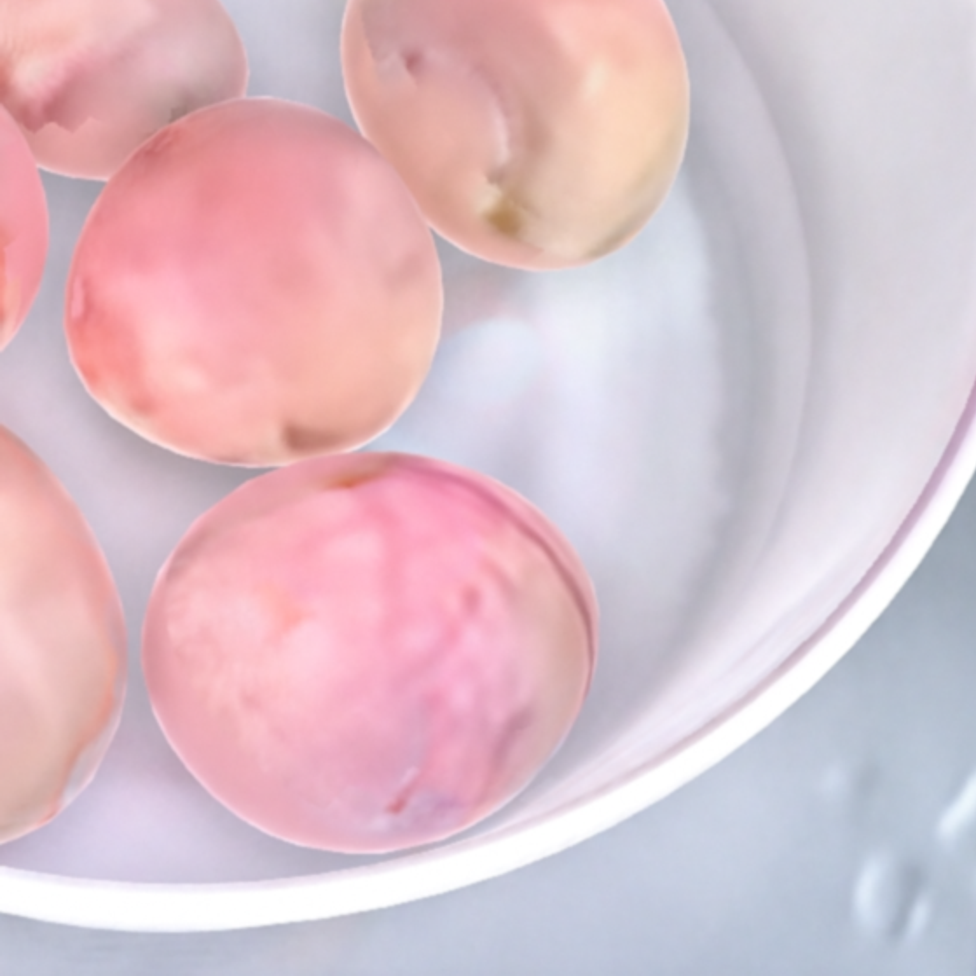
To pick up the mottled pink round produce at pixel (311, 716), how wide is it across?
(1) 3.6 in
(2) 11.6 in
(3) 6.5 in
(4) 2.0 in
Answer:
4
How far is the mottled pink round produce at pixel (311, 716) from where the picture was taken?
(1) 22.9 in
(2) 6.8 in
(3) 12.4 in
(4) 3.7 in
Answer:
3
